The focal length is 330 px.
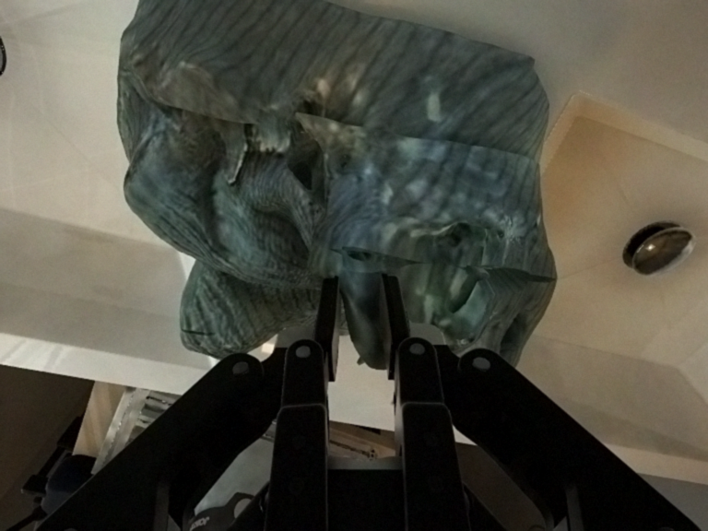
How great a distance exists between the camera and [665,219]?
39.1cm

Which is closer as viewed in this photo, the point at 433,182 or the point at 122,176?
the point at 433,182

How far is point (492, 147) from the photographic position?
6.61 inches

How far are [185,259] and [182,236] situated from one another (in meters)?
0.234

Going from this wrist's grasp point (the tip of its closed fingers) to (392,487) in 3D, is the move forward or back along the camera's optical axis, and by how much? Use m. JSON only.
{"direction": "back", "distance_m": 0.073}

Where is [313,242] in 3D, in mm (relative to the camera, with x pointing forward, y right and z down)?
(141, -17, -10)

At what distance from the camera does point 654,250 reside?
38.8cm

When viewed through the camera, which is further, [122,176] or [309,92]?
[122,176]

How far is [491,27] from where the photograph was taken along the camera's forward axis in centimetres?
18.5

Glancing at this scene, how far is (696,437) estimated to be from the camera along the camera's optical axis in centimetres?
46.0

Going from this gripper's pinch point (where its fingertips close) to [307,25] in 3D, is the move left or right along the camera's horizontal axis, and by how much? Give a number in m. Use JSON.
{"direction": "left", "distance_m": 0.024}

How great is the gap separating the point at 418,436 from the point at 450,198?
106 mm

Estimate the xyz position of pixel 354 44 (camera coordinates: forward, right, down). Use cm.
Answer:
(15.0, 0.0, -10.0)

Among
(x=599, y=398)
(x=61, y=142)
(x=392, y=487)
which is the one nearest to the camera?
(x=392, y=487)

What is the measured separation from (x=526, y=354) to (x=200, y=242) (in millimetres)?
448

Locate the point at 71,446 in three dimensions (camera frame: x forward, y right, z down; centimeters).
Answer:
(74.5, -63.6, 40.8)

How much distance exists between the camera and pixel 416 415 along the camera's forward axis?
80mm

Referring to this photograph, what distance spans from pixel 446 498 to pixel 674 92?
27.2 cm

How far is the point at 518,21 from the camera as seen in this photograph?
184mm

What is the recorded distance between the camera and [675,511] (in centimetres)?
6.7

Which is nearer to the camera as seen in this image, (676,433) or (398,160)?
(398,160)

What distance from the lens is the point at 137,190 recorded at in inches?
5.96

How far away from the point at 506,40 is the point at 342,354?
276mm

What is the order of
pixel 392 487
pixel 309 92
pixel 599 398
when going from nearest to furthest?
pixel 392 487 < pixel 309 92 < pixel 599 398

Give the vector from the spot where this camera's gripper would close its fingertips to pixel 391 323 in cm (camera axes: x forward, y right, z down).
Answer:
(-3.2, 1.0, 0.7)

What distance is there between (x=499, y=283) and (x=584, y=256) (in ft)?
1.079

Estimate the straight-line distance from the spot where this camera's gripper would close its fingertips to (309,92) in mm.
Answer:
95
